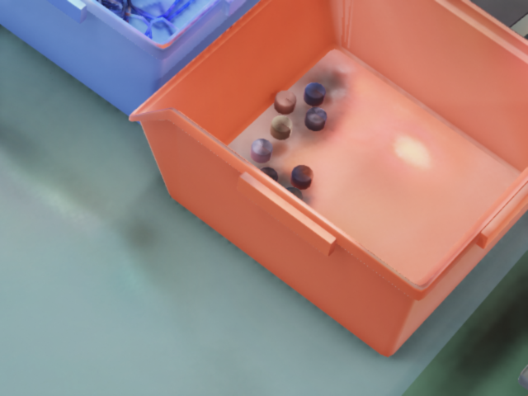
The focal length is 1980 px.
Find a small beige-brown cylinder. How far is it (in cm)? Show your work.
Pixel: (278, 124)
Edges: (278, 139), (283, 115)
Size in pixels = sqrt((283 - 278)**2 + (139 - 115)**2) = 25 px
Actual size ~ 1.0 cm
Distance from the camera = focal length * actual size / size in pixels = 1980 * 1.0 / 25 = 79.2 cm
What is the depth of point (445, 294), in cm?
79.2
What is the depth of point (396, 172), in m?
0.827
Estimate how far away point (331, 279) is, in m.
0.764
